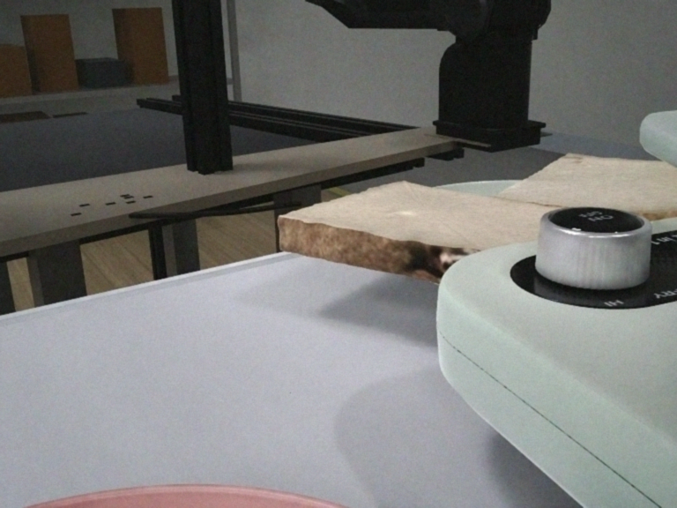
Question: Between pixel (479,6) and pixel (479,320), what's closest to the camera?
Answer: pixel (479,320)

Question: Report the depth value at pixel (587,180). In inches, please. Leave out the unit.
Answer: 16.6

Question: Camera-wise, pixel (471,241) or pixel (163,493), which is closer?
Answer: pixel (163,493)

